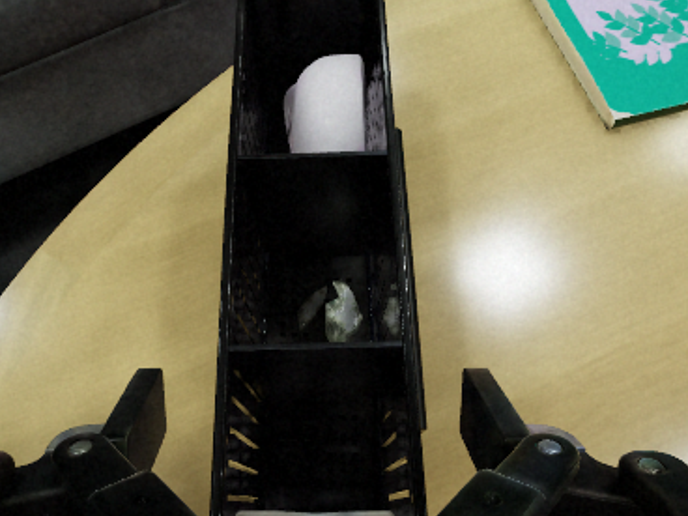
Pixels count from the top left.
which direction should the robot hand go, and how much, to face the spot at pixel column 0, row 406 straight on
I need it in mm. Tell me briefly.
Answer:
That's 151 millimeters to the left and 66 millimeters down.
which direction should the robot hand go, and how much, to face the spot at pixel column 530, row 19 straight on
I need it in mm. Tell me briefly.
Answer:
That's 145 millimeters to the right and 125 millimeters up.
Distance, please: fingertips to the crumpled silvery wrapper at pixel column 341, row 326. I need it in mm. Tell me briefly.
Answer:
approx 104 millimeters
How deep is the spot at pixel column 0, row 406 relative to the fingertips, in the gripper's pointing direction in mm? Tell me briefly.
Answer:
Roughly 93 millimeters ahead of the tips.
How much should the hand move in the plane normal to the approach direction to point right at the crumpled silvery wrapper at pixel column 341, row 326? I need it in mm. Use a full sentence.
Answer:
Move the gripper 15 millimeters to the right and 27 millimeters down.
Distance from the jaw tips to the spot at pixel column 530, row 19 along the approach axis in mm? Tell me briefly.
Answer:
About 249 millimeters along the axis.
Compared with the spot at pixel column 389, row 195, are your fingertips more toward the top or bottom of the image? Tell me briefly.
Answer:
The fingertips are nearer the bottom of the image than the spot at pixel column 389, row 195.
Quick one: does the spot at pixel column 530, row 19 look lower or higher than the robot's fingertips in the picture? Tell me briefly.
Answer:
The spot at pixel column 530, row 19 is higher in the picture.
